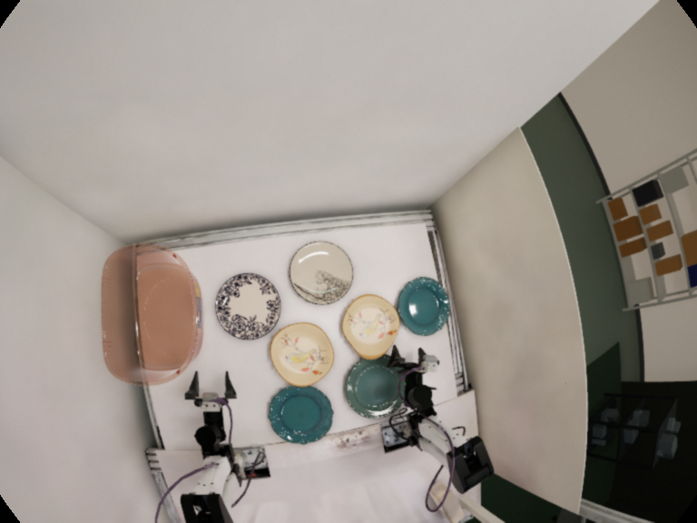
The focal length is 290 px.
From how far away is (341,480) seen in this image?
81.4cm

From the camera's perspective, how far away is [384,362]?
936 millimetres

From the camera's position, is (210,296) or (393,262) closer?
(210,296)

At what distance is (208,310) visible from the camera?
870 millimetres

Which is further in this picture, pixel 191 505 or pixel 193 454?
pixel 193 454

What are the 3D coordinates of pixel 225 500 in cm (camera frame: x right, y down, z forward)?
(-29.4, 57.2, 47.9)

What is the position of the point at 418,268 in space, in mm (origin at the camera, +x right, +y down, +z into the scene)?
(263, 25, 1060)

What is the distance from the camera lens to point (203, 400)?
1.961 ft

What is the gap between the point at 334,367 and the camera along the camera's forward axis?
3.000ft

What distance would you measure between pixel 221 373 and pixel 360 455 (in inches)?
21.70

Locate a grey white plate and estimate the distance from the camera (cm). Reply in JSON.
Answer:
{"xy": [319, 269], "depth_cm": 97.5}

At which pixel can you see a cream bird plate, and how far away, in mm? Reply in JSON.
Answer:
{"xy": [297, 364], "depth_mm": 881}

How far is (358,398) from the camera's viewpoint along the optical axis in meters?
0.894

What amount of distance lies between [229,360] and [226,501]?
0.458 meters

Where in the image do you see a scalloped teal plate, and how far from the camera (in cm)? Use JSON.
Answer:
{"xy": [418, 312], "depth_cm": 101.2}

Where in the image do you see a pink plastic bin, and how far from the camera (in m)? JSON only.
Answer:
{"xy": [160, 335], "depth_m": 0.808}

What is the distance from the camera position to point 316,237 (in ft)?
3.297

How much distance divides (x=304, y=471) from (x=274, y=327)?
0.522 meters

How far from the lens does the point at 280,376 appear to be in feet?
2.765

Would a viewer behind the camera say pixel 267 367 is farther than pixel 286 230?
No

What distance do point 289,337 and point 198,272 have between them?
381 millimetres
